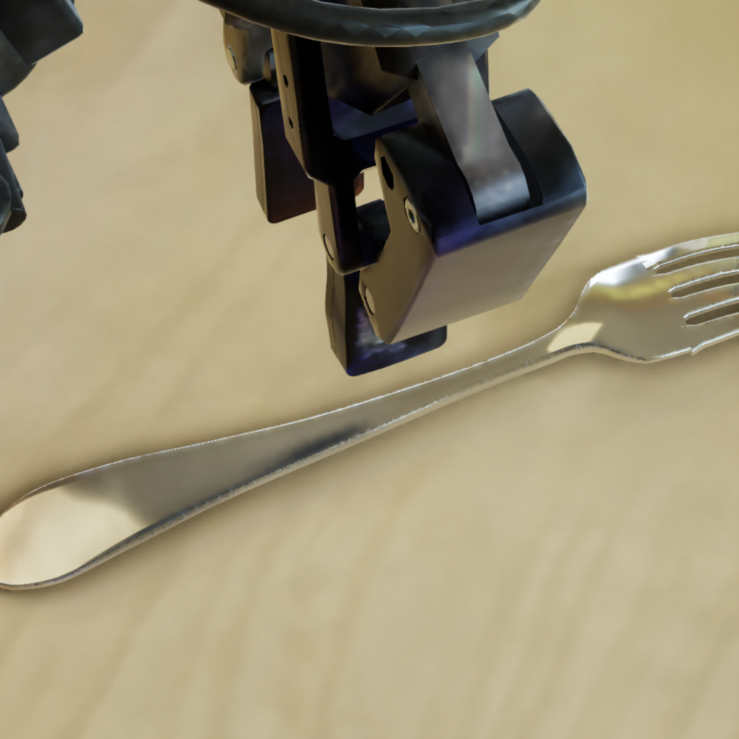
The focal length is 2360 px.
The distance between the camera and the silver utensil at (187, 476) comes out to 0.508 m.
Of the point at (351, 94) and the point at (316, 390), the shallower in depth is the point at (351, 94).
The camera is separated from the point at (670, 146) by 0.570 m.
